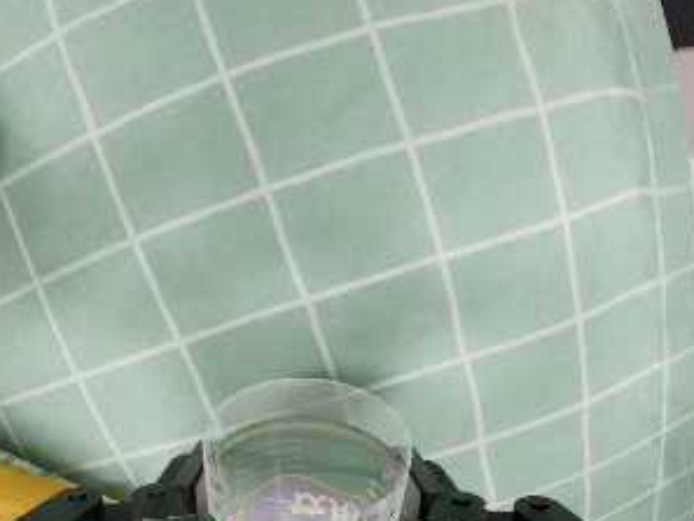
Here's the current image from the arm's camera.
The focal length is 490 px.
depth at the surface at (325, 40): 143 mm.
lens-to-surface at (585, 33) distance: 146 mm.
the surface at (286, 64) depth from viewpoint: 144 mm.
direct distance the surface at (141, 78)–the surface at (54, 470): 162 mm.
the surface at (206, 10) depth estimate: 137 mm.
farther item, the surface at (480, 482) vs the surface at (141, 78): The surface at (480, 482).
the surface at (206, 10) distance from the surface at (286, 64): 31 mm.
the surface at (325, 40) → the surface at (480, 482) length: 176 mm.
